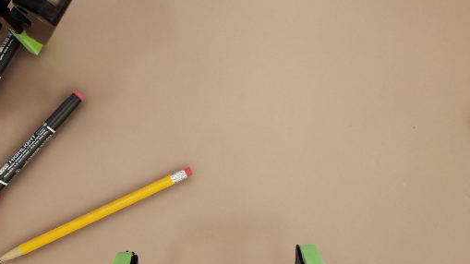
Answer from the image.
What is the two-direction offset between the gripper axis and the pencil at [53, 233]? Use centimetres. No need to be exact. left 12 cm; down 5 cm
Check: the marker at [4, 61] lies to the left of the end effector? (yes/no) yes
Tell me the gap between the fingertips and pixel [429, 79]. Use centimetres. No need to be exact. 28 cm
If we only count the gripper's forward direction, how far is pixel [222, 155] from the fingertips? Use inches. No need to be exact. 5 in
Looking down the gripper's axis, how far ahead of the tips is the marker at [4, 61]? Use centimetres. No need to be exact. 15 cm
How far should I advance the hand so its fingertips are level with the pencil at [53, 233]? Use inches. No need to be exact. 4 in
